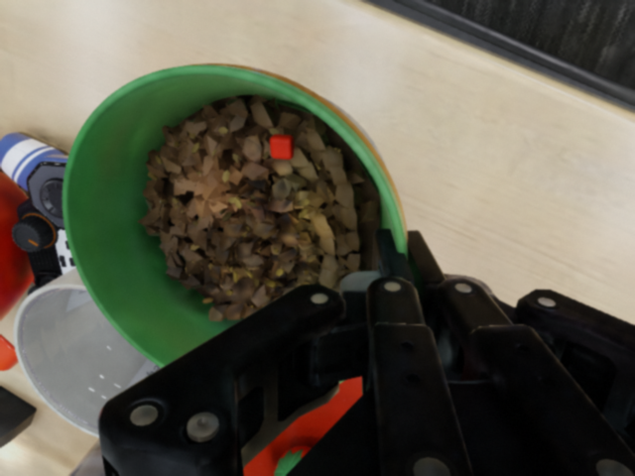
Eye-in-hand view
The depth of the tall white cup at (72, 279) exceeds that of the red bead at (279, 151) by 6cm.
The depth of point (500, 197) exceeds that of the orange bowl at (278, 76) by 14cm.
The depth of point (444, 66) exceeds that of point (141, 442) by 19cm.
